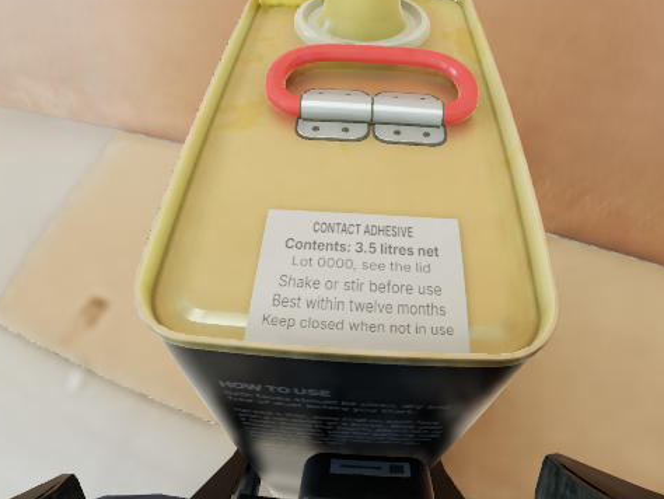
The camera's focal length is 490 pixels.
Prompt: Would the spot at [101, 53] be farther from the viewpoint than the spot at [597, 367]?
A: No
B: Yes
Response: B: Yes

Prompt: Between the spot at [626, 279] and the spot at [384, 473], which is nearer the lens?
A: the spot at [626, 279]
B: the spot at [384, 473]
Response: B: the spot at [384, 473]

Prompt: Say the depth of the spot at [88, 131].
A: 88 cm
B: 52 cm
Response: B: 52 cm

Prompt: Find the depth of the spot at [353, 126].
A: 24 cm
B: 13 cm
Response: B: 13 cm

Prompt: At what distance from the camera does the spot at [252, 435] appear?
A: 14 cm
B: 9 cm
C: 24 cm
D: 5 cm
Response: A: 14 cm

